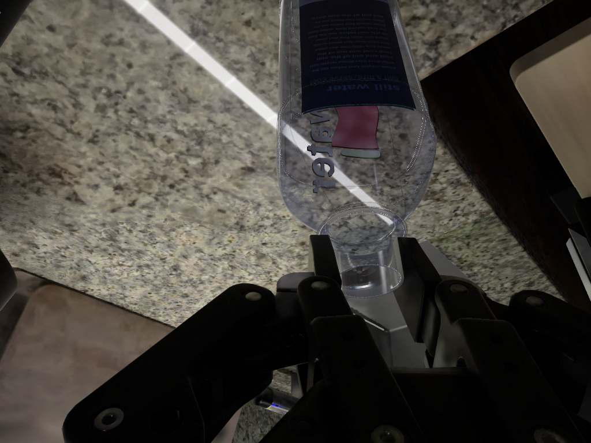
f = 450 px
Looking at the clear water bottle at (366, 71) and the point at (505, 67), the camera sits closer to the clear water bottle at (366, 71).
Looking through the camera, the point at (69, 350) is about 63.9 cm away.
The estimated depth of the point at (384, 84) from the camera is 17.0 cm.
